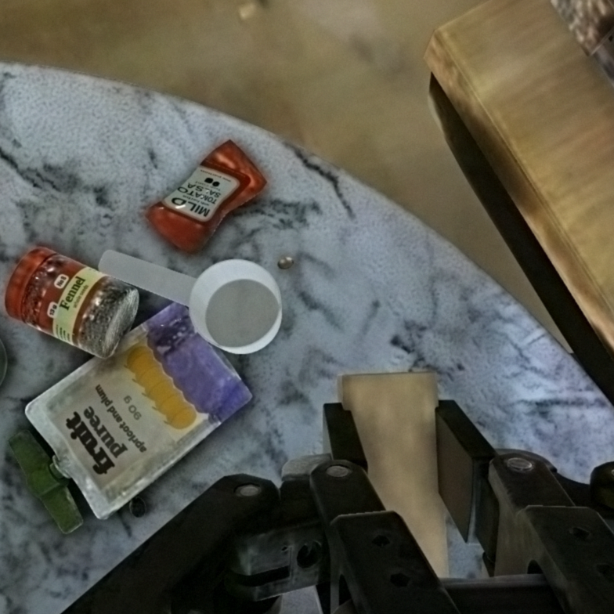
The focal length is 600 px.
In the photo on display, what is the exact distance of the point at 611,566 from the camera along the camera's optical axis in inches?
3.35

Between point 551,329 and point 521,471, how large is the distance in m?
1.078

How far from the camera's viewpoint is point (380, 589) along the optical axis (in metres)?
0.080

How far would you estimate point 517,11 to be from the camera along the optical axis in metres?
0.330

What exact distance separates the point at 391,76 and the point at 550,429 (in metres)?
0.974

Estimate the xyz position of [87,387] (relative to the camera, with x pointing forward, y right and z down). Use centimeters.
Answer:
(33.2, -12.3, 4.5)

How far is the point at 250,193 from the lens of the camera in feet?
1.177

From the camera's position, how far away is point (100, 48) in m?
1.172

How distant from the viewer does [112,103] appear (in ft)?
1.223

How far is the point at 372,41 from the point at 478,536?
1.201 meters

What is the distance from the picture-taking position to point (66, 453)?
12.91 inches

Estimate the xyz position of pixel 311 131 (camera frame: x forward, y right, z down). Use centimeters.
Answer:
(116.0, 0.8, -33.3)

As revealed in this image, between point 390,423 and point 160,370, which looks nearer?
point 390,423

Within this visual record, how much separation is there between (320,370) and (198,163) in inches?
5.76

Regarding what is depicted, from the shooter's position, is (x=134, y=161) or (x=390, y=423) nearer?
(x=390, y=423)

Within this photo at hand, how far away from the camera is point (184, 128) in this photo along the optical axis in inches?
14.64

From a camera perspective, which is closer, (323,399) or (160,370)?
(160,370)
